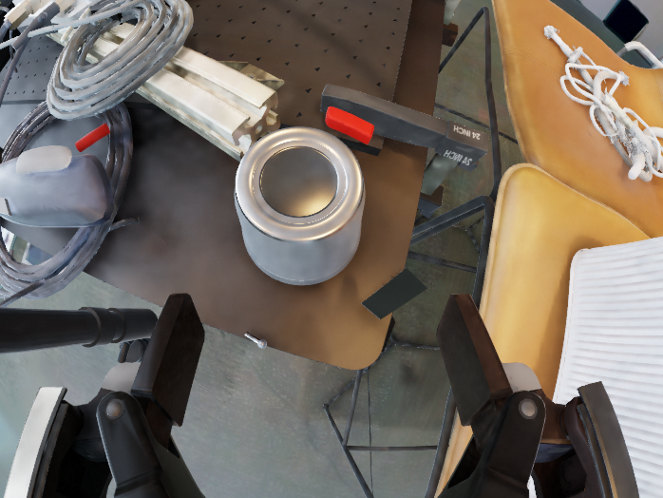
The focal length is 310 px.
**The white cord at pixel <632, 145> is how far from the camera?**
The depth is 10.3 inches.

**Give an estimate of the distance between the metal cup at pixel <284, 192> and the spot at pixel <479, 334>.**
Best guess: 3.7 inches.

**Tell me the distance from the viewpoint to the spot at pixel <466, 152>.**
I'd say 7.0 inches.

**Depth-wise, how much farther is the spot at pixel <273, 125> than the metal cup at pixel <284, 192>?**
That's about 2.4 inches.

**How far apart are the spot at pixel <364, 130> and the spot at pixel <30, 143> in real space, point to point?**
That's roughly 13.2 inches.

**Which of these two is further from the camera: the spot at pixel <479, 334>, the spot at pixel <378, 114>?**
It's the spot at pixel <378, 114>.

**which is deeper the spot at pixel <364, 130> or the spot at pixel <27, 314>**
Looks like the spot at pixel <364, 130>.

